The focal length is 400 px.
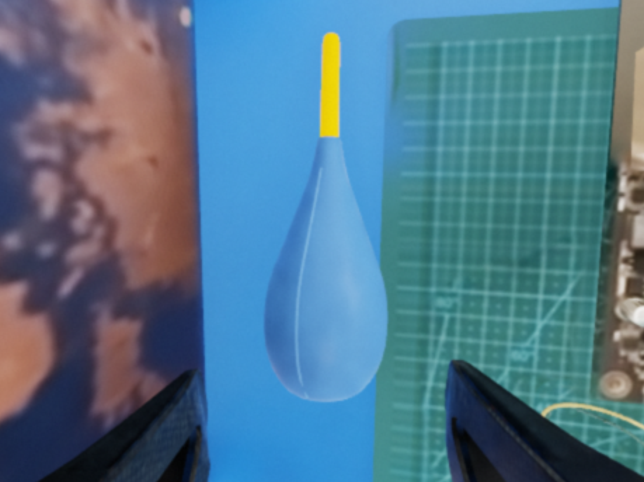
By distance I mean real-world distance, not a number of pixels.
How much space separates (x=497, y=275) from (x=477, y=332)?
2.5cm

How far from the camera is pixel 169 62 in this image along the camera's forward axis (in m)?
0.15

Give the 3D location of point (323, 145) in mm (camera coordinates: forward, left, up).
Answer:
(152, -1, 37)

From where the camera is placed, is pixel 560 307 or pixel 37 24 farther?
pixel 560 307

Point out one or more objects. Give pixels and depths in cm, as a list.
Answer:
- blue teardrop-shaped bulb (313, 321): 12.9 cm

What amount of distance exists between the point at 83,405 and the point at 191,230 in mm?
77

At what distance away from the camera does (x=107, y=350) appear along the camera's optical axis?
12.0 cm

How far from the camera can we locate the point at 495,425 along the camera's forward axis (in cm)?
6.7

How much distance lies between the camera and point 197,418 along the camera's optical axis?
0.09 meters

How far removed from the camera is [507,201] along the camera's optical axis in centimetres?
15.5

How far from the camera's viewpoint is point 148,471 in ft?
0.21

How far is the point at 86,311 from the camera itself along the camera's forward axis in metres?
0.11

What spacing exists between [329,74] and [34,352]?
0.13 m

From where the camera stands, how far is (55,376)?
101 mm

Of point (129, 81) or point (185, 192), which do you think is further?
point (185, 192)

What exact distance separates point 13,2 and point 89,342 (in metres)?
0.08

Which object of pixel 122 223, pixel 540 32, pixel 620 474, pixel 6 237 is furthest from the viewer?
pixel 540 32

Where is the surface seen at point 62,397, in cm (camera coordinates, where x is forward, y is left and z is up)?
(10.4, 6.6, -4.0)
